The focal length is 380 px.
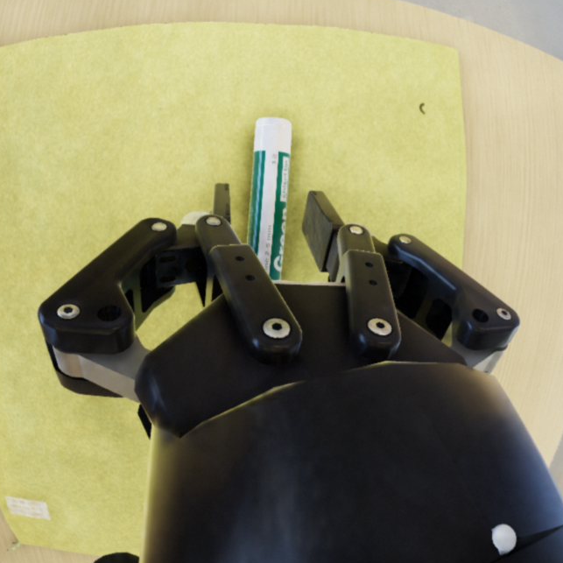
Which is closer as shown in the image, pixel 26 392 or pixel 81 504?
pixel 26 392

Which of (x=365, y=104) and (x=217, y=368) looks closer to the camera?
(x=217, y=368)

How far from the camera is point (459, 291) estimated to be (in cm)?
11.4

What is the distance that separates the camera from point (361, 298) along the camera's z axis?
0.315ft

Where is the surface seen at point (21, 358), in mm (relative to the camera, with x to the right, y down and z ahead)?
(-147, 52, 182)

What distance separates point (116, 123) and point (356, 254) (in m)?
0.14

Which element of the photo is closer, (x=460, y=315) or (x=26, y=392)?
(x=460, y=315)

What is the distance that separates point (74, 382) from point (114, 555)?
0.169ft

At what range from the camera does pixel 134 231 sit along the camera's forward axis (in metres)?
0.11

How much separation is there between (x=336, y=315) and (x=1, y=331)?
7.56 inches

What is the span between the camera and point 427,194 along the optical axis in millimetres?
211

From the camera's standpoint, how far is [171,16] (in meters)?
0.17

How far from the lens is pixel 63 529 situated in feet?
0.69

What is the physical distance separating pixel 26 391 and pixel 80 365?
0.506ft

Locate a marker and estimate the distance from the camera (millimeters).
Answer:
(277,137), 170 millimeters

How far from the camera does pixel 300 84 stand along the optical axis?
185 mm

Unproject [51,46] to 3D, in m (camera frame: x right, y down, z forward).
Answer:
(-0.125, -0.128, 0.152)

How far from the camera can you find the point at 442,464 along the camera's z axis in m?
0.04
